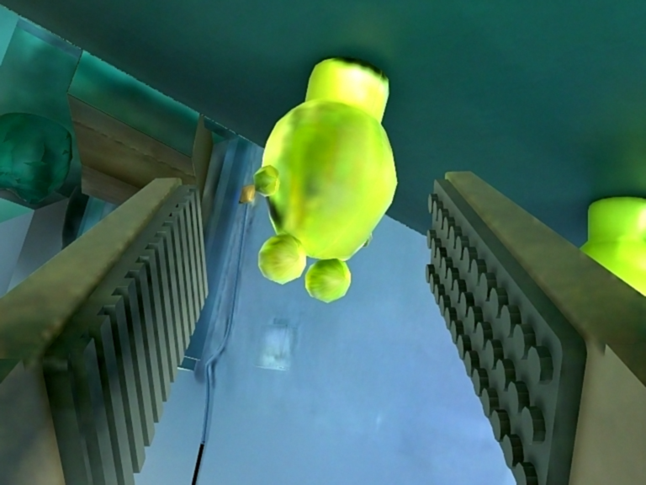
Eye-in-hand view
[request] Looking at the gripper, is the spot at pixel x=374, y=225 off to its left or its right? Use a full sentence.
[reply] With the gripper as reference, the spot at pixel x=374, y=225 sits to the right.
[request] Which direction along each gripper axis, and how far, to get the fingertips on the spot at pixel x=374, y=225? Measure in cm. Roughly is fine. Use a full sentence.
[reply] It's 1 cm right, 1 cm down and 4 cm forward in the gripper's frame.
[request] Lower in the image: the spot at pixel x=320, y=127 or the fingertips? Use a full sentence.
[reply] The fingertips are lower in the image.
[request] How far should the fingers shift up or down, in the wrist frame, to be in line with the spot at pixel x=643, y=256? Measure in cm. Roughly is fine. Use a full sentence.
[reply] In the end effector frame, the vertical misalignment between the approach axis and the spot at pixel x=643, y=256 is 3 cm down.
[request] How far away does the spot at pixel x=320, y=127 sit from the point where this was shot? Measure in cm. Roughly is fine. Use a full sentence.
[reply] The photo places the spot at pixel x=320, y=127 at a depth of 13 cm.
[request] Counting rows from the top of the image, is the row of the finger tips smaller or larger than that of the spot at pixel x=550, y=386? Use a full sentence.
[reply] The row number is smaller for the finger tips.
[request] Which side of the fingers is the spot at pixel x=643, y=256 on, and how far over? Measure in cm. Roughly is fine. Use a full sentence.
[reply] The side offset from the fingertips to the spot at pixel x=643, y=256 works out to 10 cm right.
